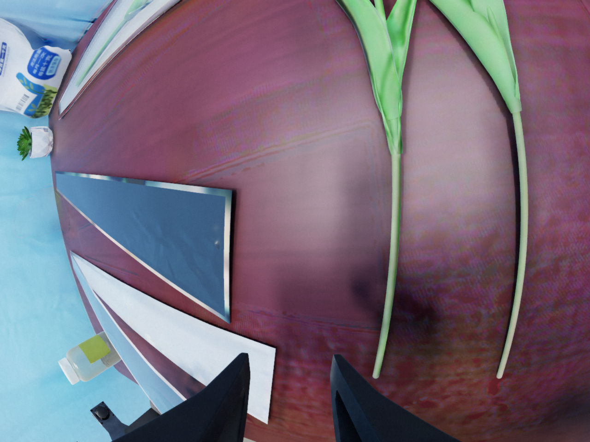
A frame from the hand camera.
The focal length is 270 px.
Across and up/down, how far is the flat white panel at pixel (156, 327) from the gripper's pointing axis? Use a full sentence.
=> The alignment correction needed for the flat white panel at pixel (156, 327) in the tool frame is 16.1 cm to the left and 11.1 cm down.
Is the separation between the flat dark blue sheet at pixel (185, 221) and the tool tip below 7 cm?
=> Nope
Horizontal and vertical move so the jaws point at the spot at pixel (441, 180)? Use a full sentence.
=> Before approaching the spot at pixel (441, 180), the arm must first move 8.1 cm to the right and 6.9 cm up.
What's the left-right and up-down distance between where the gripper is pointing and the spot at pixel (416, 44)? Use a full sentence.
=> The alignment correction needed for the spot at pixel (416, 44) in the gripper's own frame is 6.9 cm to the right and 14.6 cm up.
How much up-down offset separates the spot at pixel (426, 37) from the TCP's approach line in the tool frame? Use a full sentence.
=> In the gripper frame, the vertical correction needed to align with the spot at pixel (426, 37) is 15.1 cm up.
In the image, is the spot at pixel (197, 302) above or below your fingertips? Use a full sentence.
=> In the image, the spot at pixel (197, 302) is above the fingertips.
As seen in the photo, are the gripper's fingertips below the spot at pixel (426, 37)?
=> Yep.
